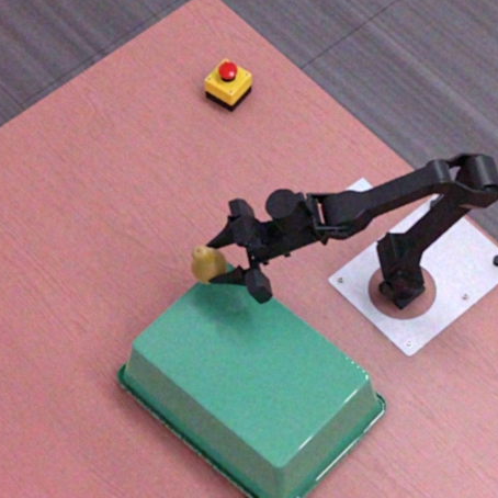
How broad is the stop button? (in cm) Tell me briefly.

Close to 9 cm.

Looking at this photo, is the stop button or the green plastic bin farther from where the picture was taken? Answer in a sentence.

The stop button, it's more distant.

Estimate how far from the lens the yellow pear is. (in cm) Answer in a sentence.

The yellow pear sits about 285 cm away.

